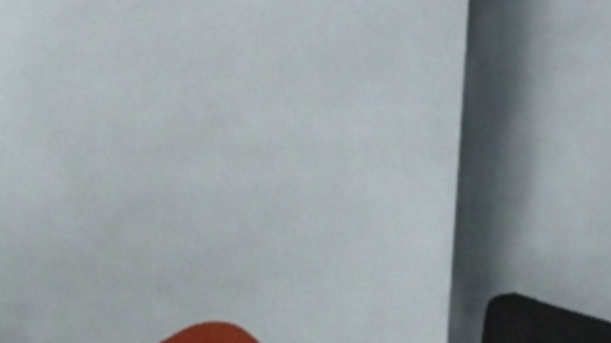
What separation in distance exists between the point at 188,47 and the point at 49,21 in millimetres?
15

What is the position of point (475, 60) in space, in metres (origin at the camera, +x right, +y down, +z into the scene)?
(0.021, -0.014, 0.134)

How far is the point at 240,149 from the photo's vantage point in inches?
4.62

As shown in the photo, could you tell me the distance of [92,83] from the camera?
11.4 centimetres

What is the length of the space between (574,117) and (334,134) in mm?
36

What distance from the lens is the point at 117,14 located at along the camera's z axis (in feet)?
0.37

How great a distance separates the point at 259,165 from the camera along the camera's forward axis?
0.12 meters

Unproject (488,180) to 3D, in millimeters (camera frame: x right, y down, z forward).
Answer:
(23, 1, 137)

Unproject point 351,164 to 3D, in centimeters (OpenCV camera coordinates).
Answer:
(0.5, -0.1, 11.9)

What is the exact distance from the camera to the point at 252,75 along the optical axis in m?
0.12

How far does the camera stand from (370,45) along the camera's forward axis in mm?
116

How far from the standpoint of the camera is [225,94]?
11.6cm

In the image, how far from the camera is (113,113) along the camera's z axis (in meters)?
0.12

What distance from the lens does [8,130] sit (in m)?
0.12
